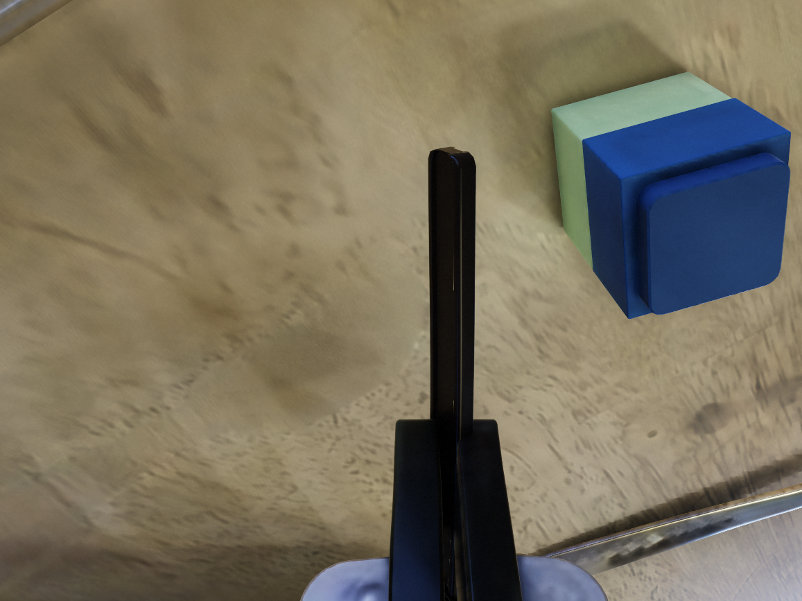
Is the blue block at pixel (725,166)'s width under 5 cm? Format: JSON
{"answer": true}

